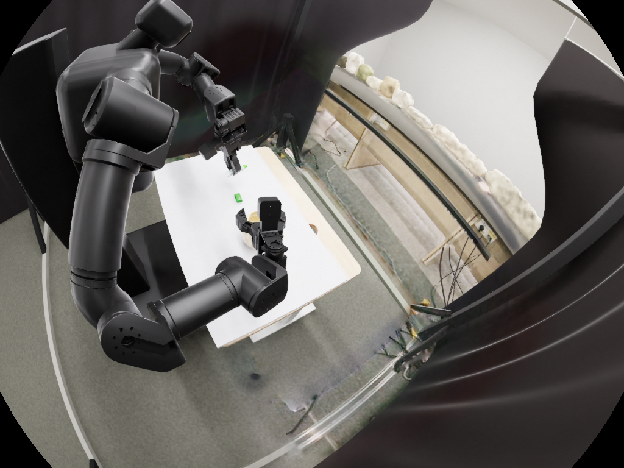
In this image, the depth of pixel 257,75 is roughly 1629 mm.
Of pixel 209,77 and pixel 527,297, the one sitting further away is pixel 527,297.
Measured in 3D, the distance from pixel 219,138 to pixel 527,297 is 1530 mm.
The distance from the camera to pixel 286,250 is 509 mm.
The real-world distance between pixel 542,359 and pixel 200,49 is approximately 2437 mm.
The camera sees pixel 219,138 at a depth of 684 mm.
